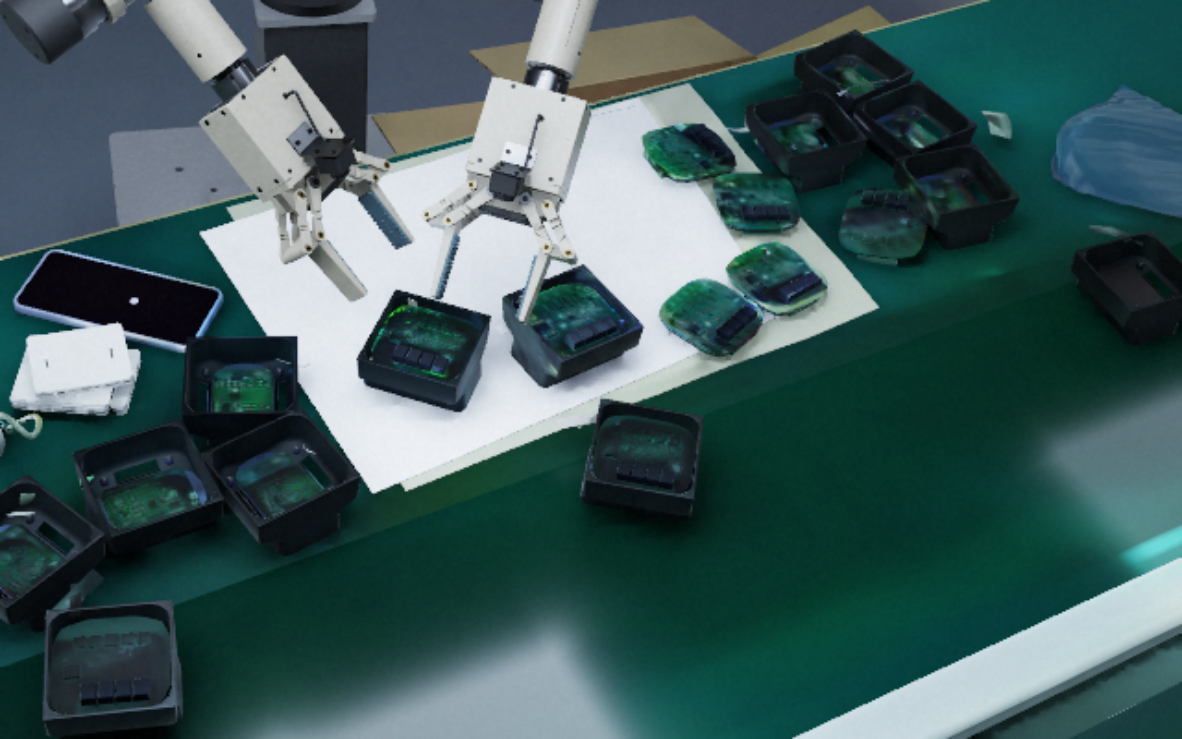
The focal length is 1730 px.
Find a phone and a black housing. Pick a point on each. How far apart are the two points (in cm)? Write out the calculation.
Phone: at (132, 300), depth ≈ 151.1 cm
Black housing: at (1105, 266), depth ≈ 166.3 cm
Difference across the image ≈ 89.4 cm
Depth difference = 166.3 − 151.1 = 15.2 cm
Straight-line distance = √(difference across the image² + depth difference²) = √(89.4² + 15.2²) = 90.7 cm
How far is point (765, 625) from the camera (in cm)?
134.9
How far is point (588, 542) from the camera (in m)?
1.388
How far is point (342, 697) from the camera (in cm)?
126.4
